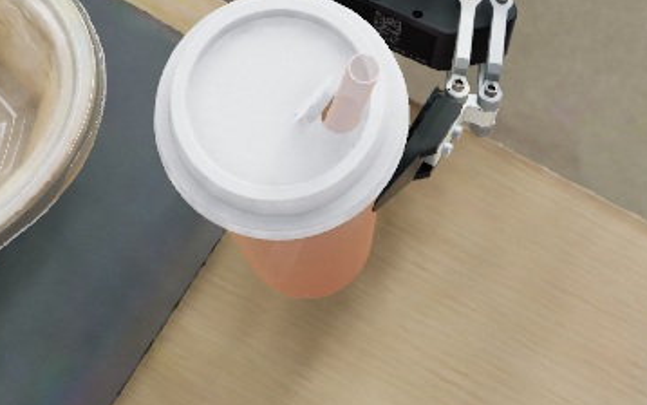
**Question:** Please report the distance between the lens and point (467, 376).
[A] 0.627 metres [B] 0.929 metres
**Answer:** [B] 0.929 metres

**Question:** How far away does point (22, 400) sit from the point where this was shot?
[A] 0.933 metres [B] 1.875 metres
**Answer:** [A] 0.933 metres

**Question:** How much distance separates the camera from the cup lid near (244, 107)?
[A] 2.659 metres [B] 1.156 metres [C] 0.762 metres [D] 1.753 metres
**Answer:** [C] 0.762 metres

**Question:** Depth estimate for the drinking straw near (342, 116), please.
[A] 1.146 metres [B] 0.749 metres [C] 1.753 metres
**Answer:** [B] 0.749 metres

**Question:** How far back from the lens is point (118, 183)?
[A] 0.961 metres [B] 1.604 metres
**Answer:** [A] 0.961 metres

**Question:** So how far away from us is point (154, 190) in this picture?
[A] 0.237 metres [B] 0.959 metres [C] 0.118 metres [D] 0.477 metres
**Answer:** [B] 0.959 metres

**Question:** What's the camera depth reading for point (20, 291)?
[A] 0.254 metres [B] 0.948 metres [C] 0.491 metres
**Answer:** [B] 0.948 metres

